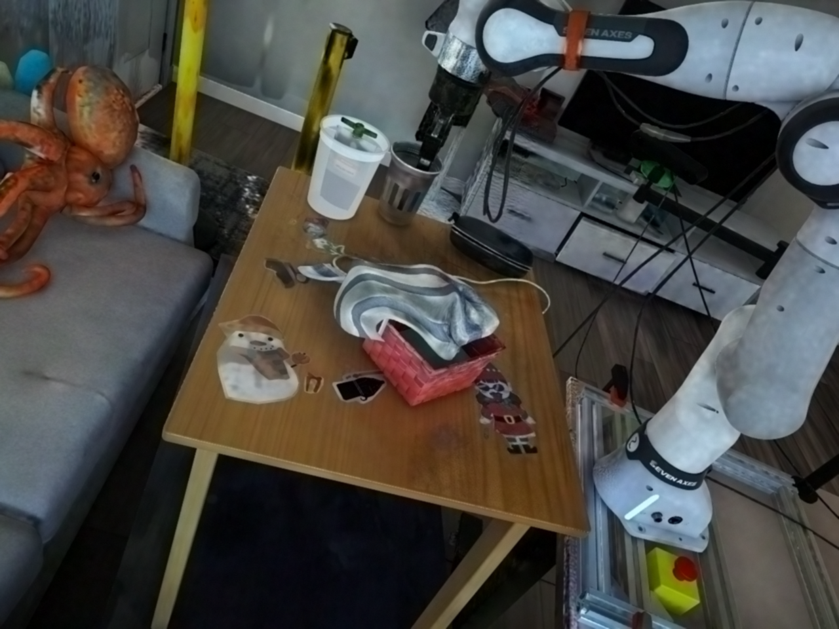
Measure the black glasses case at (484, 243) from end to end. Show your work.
Physical size: about 15.7 cm
Opposite edges: (453, 226), (530, 270)
Size in pixels = sqrt((530 - 453)^2 + (270 - 226)^2) = 89 px
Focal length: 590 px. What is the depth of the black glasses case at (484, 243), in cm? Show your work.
Depth = focal length * physical size / size in pixels = 590 * 15.7 / 89 = 104.1 cm
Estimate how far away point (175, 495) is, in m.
1.11
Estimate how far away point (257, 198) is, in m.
2.62
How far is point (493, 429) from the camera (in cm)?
77.8
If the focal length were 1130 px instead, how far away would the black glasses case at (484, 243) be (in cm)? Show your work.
Depth = focal length * physical size / size in pixels = 1130 * 15.7 / 89 = 199.3 cm
